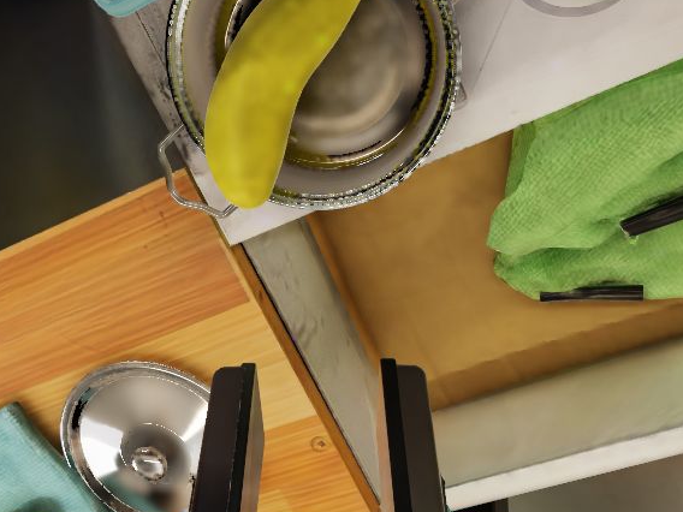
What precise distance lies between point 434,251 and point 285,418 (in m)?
0.118

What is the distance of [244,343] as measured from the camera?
0.313m

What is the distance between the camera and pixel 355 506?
0.333 meters

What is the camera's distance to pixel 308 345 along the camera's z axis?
1.088 feet

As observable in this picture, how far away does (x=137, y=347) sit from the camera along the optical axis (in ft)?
1.063

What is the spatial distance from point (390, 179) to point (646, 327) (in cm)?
19.3

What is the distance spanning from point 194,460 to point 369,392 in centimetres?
9.9

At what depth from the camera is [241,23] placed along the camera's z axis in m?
0.263

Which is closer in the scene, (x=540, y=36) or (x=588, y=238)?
(x=540, y=36)

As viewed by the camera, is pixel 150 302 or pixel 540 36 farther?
pixel 150 302

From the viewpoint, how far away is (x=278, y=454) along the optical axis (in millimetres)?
330

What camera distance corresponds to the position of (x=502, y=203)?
1.042 feet

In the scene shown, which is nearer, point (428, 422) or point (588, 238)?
point (428, 422)

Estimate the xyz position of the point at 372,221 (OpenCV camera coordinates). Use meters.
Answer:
(0.016, -0.018, 0.380)

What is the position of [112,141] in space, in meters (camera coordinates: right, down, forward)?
(-0.078, -0.039, 0.245)

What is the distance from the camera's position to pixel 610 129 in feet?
0.953

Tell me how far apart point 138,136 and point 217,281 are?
0.073 metres
